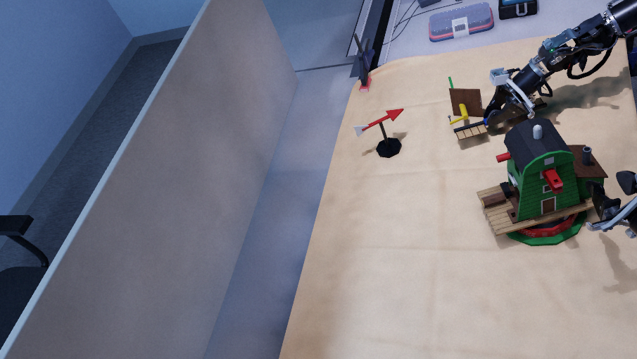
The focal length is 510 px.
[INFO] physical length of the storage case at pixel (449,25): 0.19 meters.
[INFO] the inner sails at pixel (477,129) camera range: 1.22 meters.
